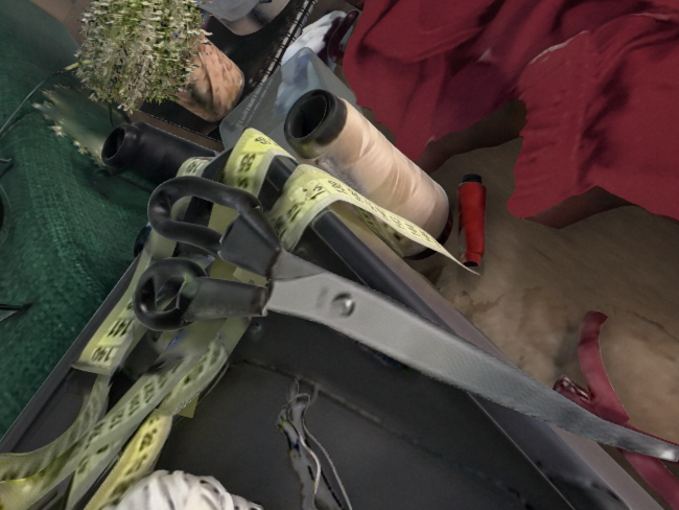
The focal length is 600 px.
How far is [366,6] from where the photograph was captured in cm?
38.4

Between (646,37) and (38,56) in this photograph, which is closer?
(646,37)

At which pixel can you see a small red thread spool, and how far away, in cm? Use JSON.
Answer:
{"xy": [467, 242], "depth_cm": 31.7}

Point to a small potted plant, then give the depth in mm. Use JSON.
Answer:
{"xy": [161, 41], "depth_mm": 442}

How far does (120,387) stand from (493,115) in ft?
0.729

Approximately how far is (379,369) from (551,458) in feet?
0.196

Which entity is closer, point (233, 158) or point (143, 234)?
point (233, 158)

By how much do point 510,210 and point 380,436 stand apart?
146mm

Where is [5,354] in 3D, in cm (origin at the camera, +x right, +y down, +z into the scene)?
(-18.4, 5.5, 33.3)

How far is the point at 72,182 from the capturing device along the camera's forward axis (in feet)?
1.394

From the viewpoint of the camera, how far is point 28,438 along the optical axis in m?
0.297

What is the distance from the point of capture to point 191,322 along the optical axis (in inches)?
8.87

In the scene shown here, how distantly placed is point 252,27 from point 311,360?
422 millimetres

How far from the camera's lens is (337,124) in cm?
26.9

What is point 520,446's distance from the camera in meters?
0.142

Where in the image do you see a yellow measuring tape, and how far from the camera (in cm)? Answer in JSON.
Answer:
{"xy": [0, 473], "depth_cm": 26.1}

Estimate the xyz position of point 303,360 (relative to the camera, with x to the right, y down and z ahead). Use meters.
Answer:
(-0.012, 0.035, 0.204)

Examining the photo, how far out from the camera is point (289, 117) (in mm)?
284

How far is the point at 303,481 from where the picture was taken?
18.6 cm

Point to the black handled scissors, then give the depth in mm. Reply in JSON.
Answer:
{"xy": [359, 307], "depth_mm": 171}

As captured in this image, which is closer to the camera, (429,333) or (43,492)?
(429,333)
